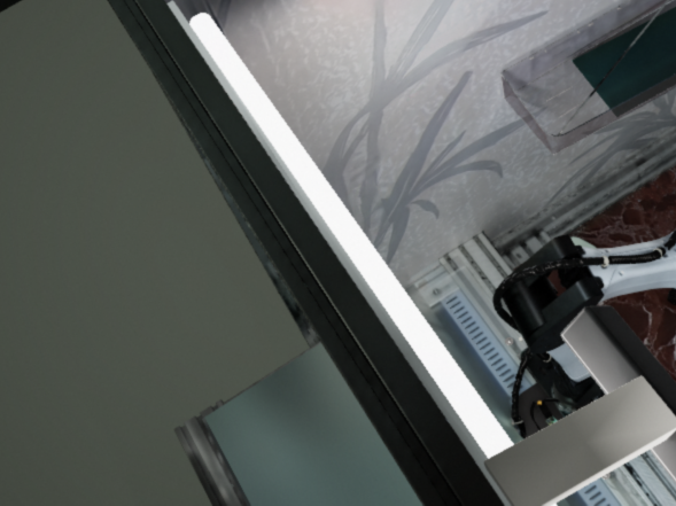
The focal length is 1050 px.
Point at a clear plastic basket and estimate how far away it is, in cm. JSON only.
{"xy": [576, 116], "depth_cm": 148.5}
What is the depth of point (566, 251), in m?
1.27
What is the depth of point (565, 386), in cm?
155.2
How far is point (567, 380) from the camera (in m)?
1.55
